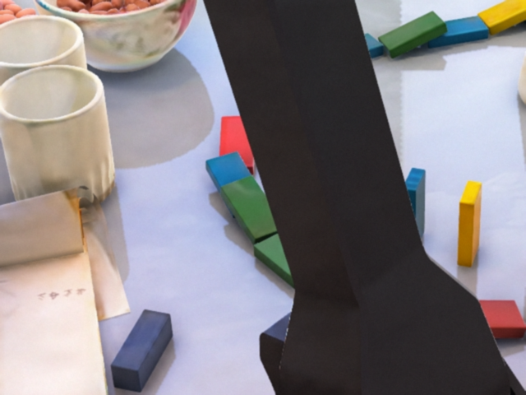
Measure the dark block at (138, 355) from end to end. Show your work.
True size ≈ 4.7 cm
Opposite edges: (120, 388), (163, 312)
Size in pixels = √((163 − 120)² + (388 − 312)²) = 87 px
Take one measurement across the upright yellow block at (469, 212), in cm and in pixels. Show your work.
True size ≈ 4.8 cm
Opposite edges: (467, 266), (471, 181)
Size in pixels = √((471 − 467)² + (266 − 181)²) = 85 px
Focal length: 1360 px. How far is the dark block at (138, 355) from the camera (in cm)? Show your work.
Distance = focal length × true size / size in pixels = 1360 × 4.7 / 87 = 73.5 cm
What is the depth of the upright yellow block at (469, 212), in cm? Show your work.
Distance = focal length × true size / size in pixels = 1360 × 4.8 / 85 = 76.8 cm
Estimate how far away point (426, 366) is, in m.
0.49
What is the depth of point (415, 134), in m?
0.86
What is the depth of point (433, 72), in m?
0.92
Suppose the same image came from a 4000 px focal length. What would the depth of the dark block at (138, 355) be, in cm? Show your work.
Distance = focal length × true size / size in pixels = 4000 × 4.7 / 87 = 216.1 cm
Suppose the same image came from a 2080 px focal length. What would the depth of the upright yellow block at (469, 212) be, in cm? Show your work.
Distance = focal length × true size / size in pixels = 2080 × 4.8 / 85 = 117.5 cm
